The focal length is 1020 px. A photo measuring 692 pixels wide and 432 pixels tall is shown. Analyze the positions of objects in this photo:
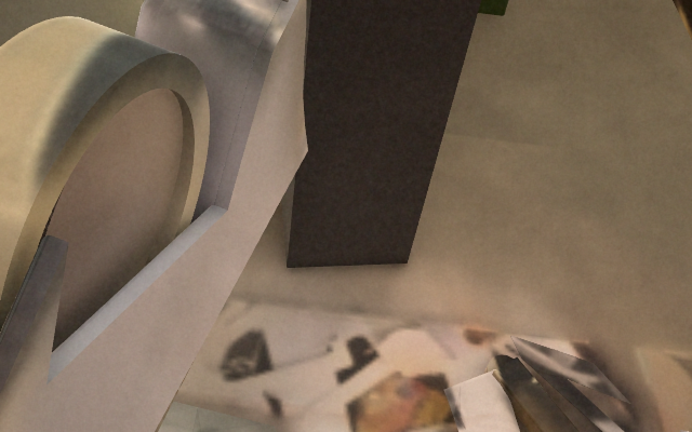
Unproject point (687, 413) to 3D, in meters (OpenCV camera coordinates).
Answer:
(0.370, 0.214, 1.104)

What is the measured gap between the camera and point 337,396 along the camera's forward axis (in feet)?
3.545

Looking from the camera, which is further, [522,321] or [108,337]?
[522,321]

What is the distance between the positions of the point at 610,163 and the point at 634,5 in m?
0.297

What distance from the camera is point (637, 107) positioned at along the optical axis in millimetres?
1346

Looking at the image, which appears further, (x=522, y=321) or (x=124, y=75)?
(x=522, y=321)

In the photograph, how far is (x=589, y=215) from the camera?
4.071ft

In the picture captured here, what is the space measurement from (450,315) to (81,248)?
960 mm

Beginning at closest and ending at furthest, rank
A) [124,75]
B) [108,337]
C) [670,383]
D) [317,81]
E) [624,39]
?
[124,75] → [108,337] → [317,81] → [670,383] → [624,39]

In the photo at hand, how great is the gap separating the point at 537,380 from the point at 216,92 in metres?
0.913

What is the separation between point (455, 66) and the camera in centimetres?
89.9

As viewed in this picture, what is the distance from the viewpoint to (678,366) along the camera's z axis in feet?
3.723

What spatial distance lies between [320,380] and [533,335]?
247 millimetres

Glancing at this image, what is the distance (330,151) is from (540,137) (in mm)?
415

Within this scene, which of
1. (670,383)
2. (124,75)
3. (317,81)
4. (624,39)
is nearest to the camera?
(124,75)

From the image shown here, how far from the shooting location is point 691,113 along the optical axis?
1348 millimetres

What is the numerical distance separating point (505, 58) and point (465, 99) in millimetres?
97

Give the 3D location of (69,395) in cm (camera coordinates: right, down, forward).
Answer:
(-5.6, 3.6, 20.5)

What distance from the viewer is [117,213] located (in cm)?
22.0

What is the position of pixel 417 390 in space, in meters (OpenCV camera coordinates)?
(0.077, 0.188, 1.092)

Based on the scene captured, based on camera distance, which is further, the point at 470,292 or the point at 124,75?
the point at 470,292

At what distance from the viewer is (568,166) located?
1280 mm

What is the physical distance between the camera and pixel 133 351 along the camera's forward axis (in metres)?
0.236
